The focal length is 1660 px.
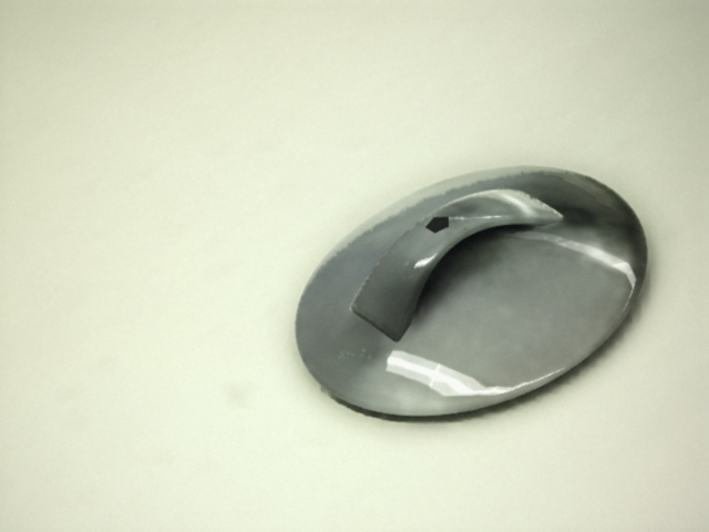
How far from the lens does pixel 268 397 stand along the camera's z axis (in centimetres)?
34.8

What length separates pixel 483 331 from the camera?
32.9cm

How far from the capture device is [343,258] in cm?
36.1

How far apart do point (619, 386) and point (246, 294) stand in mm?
95

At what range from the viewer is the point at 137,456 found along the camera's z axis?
1.137 ft

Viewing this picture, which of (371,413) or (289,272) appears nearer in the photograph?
(371,413)

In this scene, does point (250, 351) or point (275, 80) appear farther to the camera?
point (275, 80)

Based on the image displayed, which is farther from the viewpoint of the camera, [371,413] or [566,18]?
[566,18]

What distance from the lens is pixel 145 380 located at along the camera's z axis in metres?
0.364

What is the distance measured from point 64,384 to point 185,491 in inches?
2.03

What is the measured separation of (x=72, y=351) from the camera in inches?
14.92

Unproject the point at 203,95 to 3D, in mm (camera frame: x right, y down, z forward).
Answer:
(-40, -45, 443)

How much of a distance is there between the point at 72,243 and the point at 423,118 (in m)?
0.092

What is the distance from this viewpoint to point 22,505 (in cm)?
34.6

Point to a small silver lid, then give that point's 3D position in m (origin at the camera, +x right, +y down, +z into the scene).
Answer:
[479, 282], at (0.025, 0.003, 0.336)

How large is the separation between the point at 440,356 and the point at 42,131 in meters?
0.171

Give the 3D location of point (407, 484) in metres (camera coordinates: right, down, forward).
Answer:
(0.010, 0.042, 0.318)

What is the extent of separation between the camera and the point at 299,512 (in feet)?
1.053
